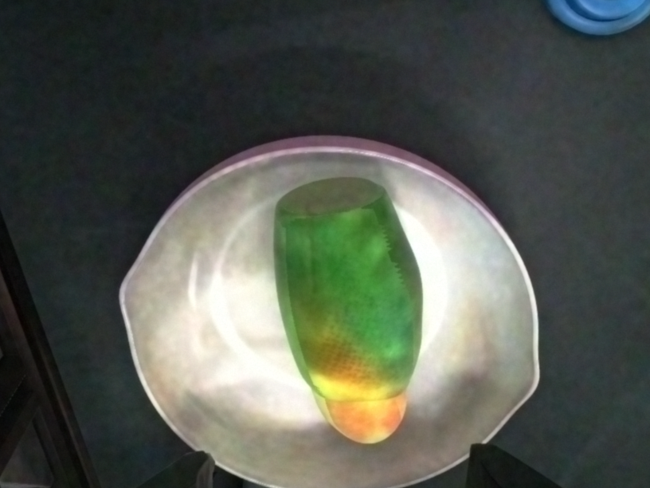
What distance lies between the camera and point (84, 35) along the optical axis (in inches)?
8.53

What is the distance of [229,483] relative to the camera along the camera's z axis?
285mm

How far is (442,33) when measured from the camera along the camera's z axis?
0.216 meters

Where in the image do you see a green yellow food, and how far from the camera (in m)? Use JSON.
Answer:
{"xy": [377, 330], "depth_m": 0.213}

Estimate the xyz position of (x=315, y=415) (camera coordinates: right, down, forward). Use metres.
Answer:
(-0.003, 0.057, 0.265)

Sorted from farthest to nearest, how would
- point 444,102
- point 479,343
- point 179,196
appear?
point 479,343 → point 444,102 → point 179,196

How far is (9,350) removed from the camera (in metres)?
0.239

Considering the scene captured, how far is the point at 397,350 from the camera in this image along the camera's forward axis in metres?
0.220

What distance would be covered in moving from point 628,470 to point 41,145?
0.228 metres

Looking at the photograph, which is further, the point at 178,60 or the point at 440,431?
the point at 440,431

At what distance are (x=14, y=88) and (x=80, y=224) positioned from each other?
0.046m

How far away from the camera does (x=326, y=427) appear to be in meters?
0.265

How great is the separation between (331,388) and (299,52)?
96mm

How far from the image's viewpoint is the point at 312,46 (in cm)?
21.8

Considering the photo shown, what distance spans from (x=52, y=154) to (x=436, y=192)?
115 millimetres

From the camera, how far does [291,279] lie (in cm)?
21.2

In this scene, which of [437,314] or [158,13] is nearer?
[158,13]

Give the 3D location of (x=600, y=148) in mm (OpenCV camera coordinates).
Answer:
(82, -29, 230)
